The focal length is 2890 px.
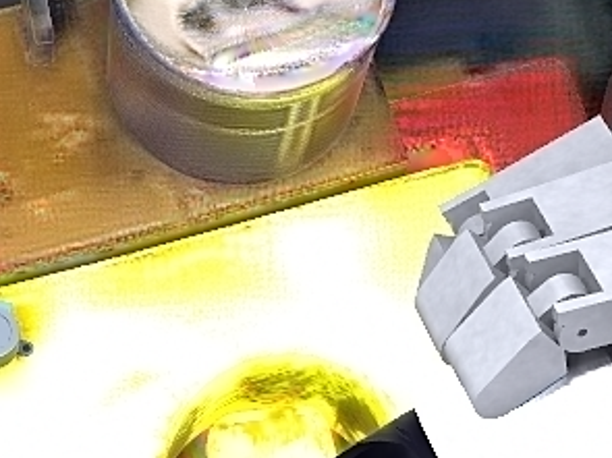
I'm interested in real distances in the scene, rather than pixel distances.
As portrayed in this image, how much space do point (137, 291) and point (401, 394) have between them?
12.8 cm

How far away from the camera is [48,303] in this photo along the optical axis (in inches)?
51.27

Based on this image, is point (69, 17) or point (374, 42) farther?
point (69, 17)

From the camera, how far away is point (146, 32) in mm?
1294

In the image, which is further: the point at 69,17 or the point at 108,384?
the point at 69,17

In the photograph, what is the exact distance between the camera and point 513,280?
806 mm

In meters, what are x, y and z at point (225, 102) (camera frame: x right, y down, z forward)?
(-0.035, -0.055, 1.265)

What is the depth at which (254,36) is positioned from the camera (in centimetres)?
131.4

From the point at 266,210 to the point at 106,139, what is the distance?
8.2cm

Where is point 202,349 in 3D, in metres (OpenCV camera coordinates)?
(-0.047, 0.054, 1.304)

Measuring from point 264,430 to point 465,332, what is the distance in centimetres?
55.2

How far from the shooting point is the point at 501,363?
2.609 feet

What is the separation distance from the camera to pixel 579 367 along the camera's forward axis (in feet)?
2.671

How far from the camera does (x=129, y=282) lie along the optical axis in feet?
4.301

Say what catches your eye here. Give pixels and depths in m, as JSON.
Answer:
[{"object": "small grey block", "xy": [38, 1], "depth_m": 1.351}]

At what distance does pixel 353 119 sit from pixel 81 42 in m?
0.134

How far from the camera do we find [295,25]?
1.318m
